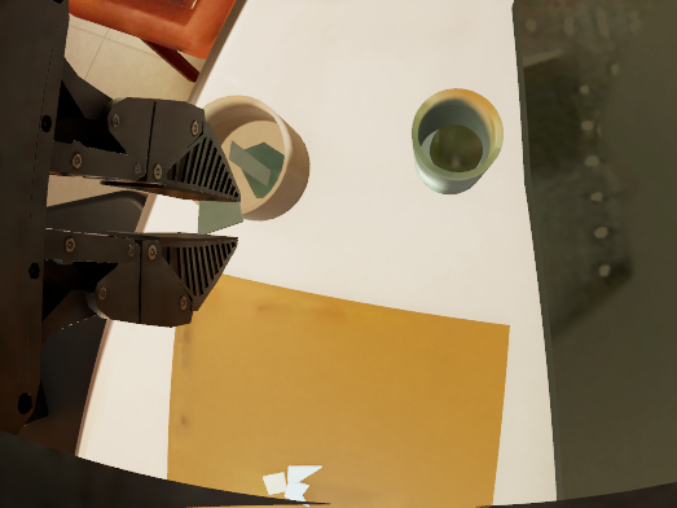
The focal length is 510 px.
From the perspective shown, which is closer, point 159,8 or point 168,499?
point 168,499

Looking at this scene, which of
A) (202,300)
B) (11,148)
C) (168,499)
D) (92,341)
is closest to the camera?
(168,499)

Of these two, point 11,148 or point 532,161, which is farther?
point 532,161

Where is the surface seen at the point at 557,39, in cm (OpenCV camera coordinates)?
(11.5, -11.2, 23.2)

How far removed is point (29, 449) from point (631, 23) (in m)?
0.300

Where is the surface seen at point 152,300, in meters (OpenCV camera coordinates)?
(-0.056, 0.015, 0.144)

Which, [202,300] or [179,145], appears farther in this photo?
[202,300]

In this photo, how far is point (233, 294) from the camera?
0.278 metres

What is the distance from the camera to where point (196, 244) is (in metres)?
0.172

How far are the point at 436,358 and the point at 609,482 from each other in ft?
0.399

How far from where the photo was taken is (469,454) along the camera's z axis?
0.848 ft

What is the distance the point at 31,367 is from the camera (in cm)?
7.5

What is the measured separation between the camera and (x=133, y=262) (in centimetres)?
13.3

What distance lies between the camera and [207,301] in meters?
0.281

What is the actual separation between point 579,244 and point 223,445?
0.227 metres

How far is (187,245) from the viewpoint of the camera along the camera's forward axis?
6.50 inches

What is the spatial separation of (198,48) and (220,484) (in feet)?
1.627

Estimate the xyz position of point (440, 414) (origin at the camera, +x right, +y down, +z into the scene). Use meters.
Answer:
(0.052, 0.087, 0.261)

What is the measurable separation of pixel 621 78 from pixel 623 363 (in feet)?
0.500

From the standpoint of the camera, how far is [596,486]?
233 mm

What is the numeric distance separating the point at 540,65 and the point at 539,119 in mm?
30

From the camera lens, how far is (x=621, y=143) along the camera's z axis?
0.227m

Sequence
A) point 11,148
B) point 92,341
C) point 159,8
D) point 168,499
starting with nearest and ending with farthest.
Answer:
point 168,499
point 11,148
point 159,8
point 92,341
